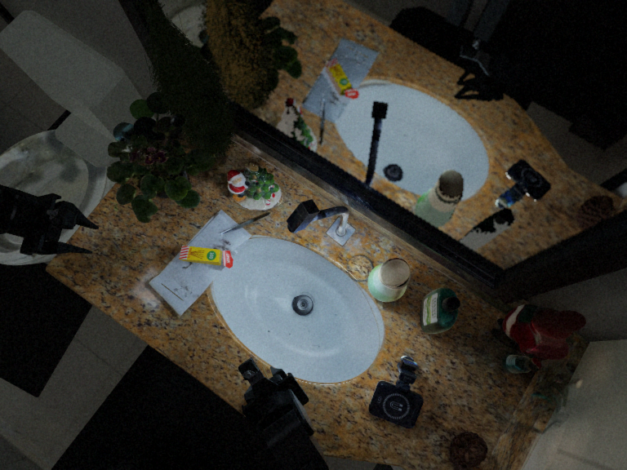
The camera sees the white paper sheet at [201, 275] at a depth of 944 millimeters.
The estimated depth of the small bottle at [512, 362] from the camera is 851 millimeters.
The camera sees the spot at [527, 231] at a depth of 613 millimeters.
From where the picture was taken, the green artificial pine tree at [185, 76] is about 658 millimeters away.
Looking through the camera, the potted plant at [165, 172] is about 939 millimeters away.
